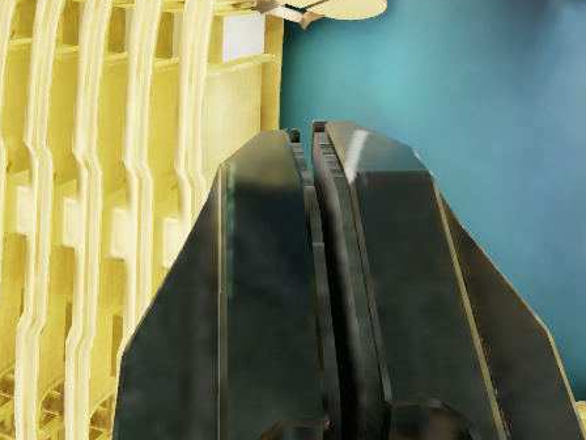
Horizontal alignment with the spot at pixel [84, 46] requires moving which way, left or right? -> It's left for the spot at pixel [84, 46].
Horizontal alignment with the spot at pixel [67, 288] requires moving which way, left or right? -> It's left for the spot at pixel [67, 288].
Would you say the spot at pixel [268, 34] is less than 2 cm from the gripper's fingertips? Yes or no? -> No.
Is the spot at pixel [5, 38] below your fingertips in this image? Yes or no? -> No.
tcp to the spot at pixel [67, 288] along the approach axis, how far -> Approximately 2.0 cm.
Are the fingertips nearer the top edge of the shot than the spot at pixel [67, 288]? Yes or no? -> Yes.
